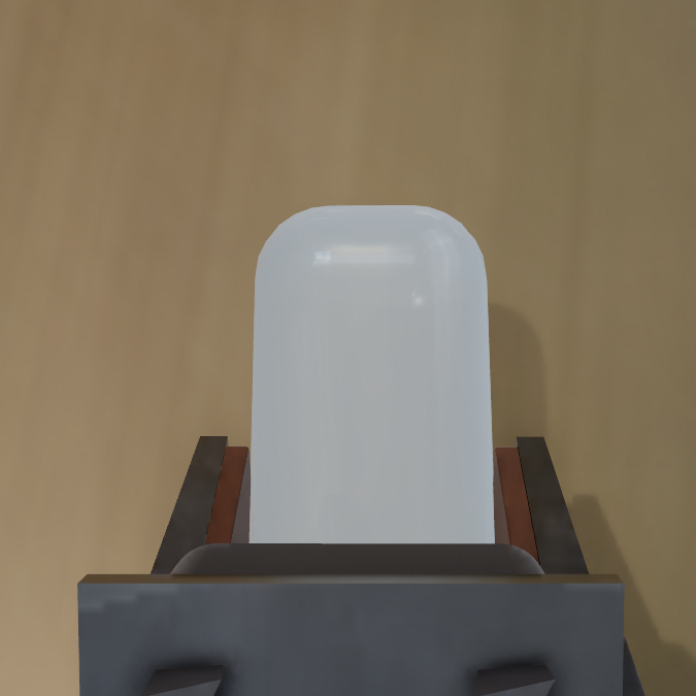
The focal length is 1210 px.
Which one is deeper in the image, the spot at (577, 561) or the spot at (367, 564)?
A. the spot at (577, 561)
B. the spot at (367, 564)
A
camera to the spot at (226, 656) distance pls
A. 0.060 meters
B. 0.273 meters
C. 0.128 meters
A
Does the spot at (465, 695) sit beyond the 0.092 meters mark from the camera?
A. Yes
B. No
B
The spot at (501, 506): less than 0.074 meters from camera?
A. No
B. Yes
A
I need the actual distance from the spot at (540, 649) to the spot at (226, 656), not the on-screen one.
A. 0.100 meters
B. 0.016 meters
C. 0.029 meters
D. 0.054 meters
B
